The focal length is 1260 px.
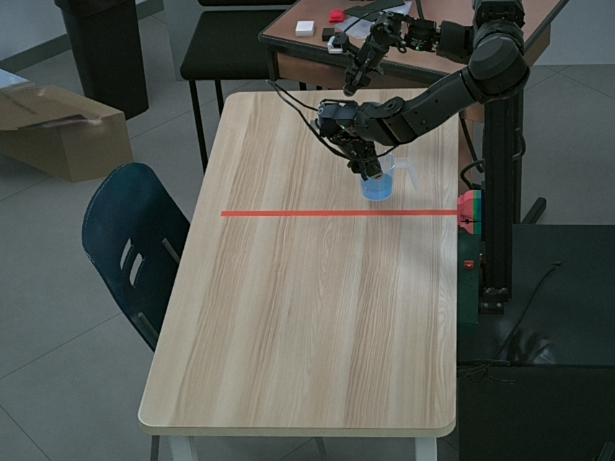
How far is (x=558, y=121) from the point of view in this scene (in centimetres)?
442.9

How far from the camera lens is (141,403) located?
2408 millimetres

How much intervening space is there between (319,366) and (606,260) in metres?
0.892

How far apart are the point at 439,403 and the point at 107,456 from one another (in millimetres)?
1285

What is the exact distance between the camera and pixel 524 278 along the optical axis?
116.33 inches

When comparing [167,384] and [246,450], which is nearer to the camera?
[167,384]

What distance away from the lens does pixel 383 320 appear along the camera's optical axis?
253.9 centimetres

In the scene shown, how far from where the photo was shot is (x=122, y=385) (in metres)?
3.543

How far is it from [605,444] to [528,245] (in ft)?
1.704

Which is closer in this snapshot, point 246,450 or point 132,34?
point 246,450

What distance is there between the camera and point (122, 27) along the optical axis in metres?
4.460

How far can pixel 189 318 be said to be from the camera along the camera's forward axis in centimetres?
259.5

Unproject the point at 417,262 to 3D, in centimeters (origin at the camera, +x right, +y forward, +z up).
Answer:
(23.4, 267.9, -6.8)

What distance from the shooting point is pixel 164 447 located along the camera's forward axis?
3338mm

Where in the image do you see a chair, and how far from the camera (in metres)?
(144, 206), 2.977 metres

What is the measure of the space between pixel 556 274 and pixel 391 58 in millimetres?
772

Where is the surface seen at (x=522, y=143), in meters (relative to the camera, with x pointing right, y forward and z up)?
(0.465, 2.712, 0.188)

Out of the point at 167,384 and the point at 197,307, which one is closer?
the point at 167,384
